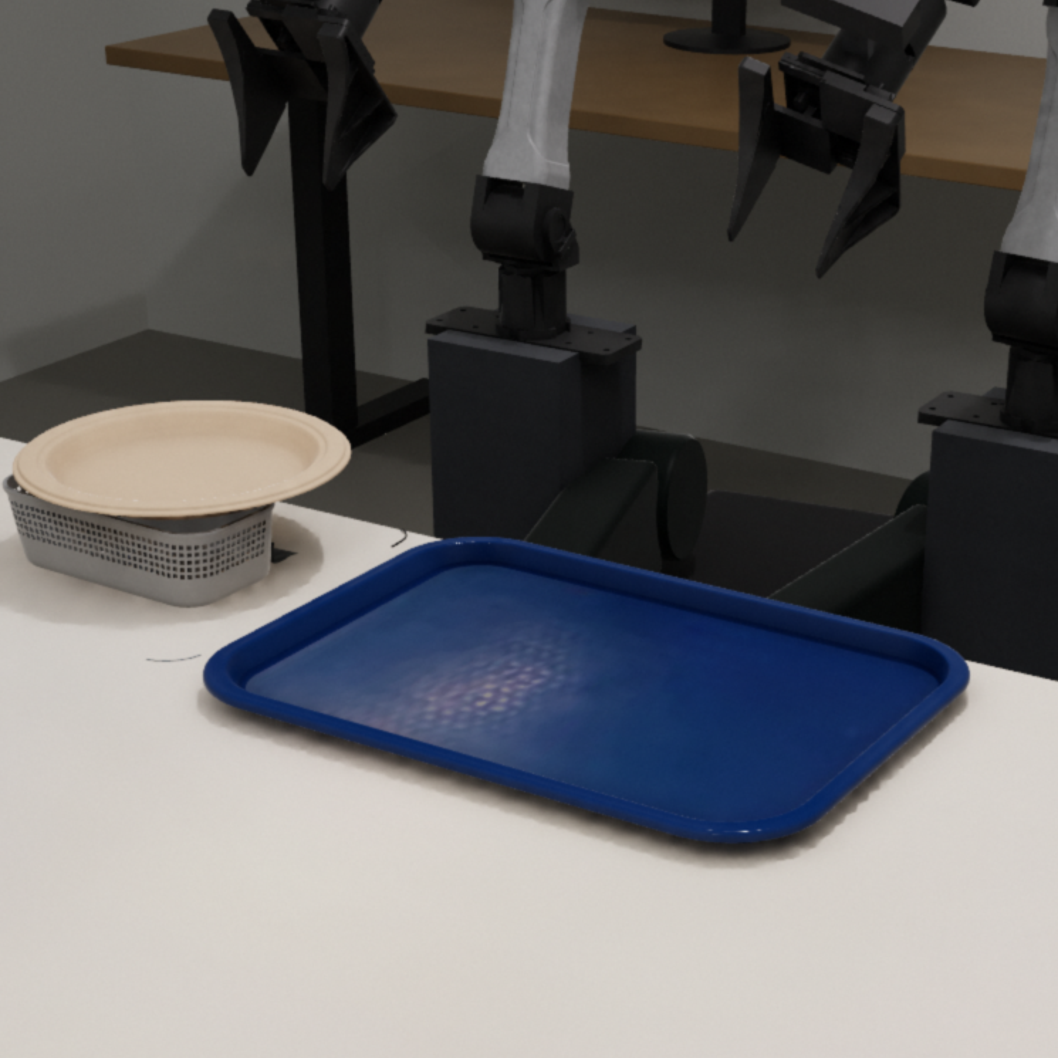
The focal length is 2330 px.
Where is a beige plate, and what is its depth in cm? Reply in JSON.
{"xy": [189, 457], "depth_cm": 164.2}
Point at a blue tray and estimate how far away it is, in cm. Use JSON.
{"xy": [722, 682], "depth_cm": 145.8}
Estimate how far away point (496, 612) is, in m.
1.55
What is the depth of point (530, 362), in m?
2.09
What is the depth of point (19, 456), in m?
1.59
